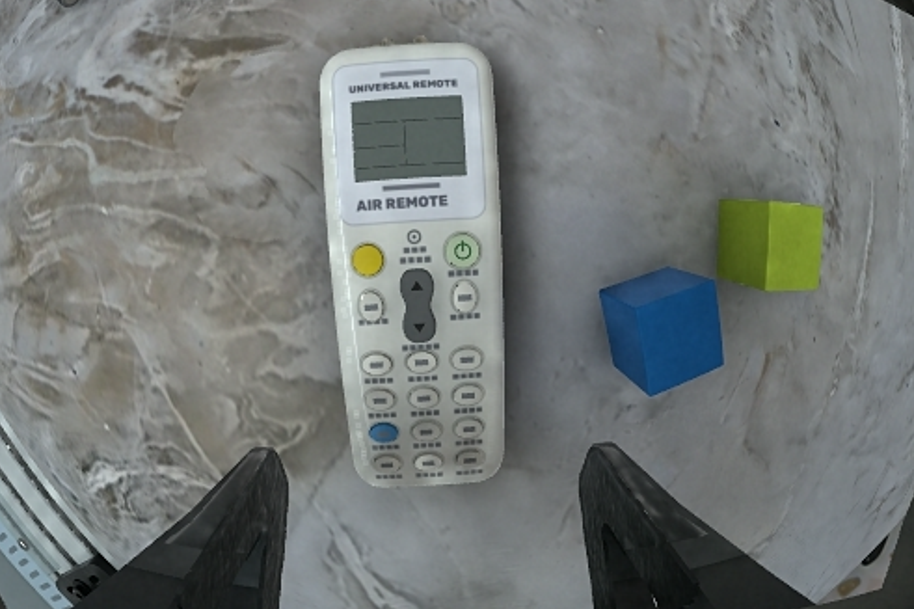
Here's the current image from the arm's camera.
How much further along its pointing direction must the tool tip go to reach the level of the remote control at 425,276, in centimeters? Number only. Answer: 4.0
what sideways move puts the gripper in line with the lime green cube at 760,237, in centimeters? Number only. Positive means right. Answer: 10.7
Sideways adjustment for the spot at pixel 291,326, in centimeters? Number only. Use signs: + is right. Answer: -4.7
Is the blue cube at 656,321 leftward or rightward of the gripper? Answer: right
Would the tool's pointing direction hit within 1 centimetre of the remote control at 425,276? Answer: No
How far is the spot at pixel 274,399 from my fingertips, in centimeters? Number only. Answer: 7.6
